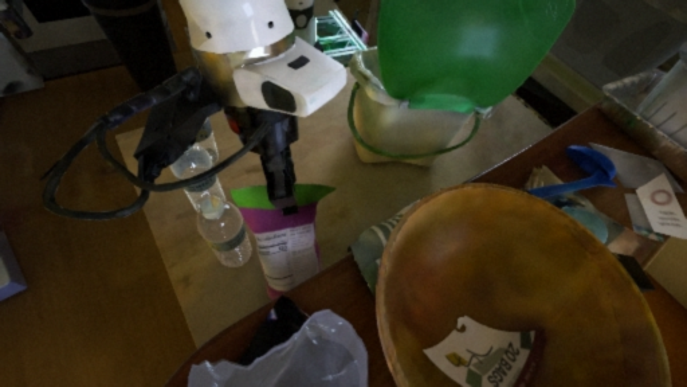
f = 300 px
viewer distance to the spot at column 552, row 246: 369 mm.
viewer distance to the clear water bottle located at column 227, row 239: 430 mm.
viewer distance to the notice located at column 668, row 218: 538 mm.
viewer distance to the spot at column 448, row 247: 409 mm.
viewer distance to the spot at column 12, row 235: 1335 mm.
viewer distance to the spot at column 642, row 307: 302 mm.
